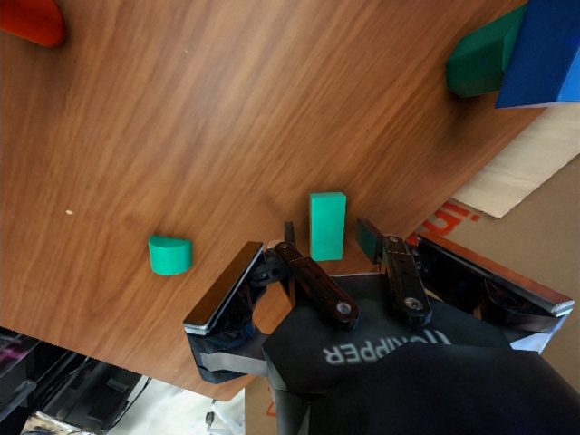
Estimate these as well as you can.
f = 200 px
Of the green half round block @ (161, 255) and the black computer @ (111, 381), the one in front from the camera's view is the green half round block.
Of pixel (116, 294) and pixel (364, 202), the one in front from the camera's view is pixel (364, 202).
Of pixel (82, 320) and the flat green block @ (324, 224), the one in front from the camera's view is the flat green block @ (324, 224).
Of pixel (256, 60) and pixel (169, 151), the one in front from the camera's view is pixel (256, 60).
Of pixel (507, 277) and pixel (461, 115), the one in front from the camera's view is pixel (507, 277).
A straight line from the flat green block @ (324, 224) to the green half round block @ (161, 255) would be 14.3 cm long.
